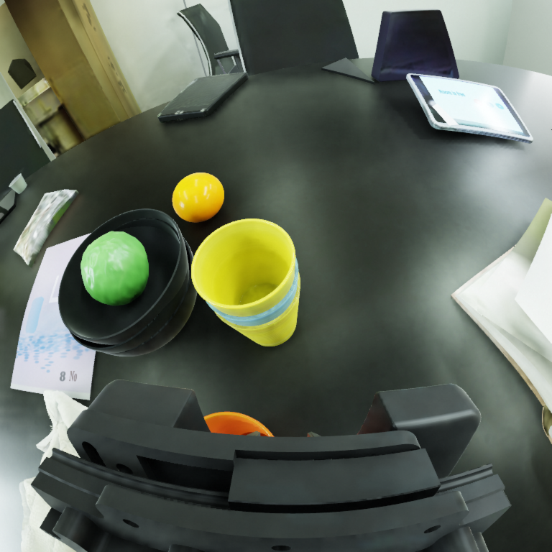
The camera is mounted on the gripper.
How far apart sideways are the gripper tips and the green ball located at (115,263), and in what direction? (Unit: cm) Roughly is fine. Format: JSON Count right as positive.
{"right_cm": -17}

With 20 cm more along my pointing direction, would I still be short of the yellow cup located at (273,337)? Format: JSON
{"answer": false}

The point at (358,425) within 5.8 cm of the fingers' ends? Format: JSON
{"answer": false}

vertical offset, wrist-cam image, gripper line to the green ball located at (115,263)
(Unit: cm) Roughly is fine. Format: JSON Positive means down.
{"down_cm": -7}

